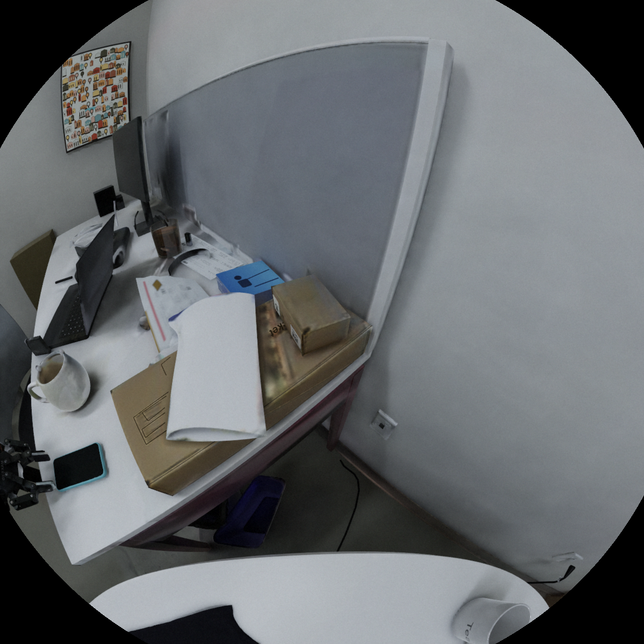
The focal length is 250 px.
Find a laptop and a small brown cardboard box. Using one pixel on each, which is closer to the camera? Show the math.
Laptop: at (94, 285), depth ≈ 47.3 cm
Small brown cardboard box: at (309, 325), depth ≈ 37.7 cm
Comparison: 37.7 < 47.3
Closer to the camera: small brown cardboard box
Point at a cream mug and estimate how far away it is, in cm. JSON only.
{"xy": [67, 385], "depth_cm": 28.8}
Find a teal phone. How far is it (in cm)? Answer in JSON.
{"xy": [82, 472], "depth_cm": 24.1}
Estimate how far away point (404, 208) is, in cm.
30.6
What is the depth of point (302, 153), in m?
0.38
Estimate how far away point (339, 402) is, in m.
0.58
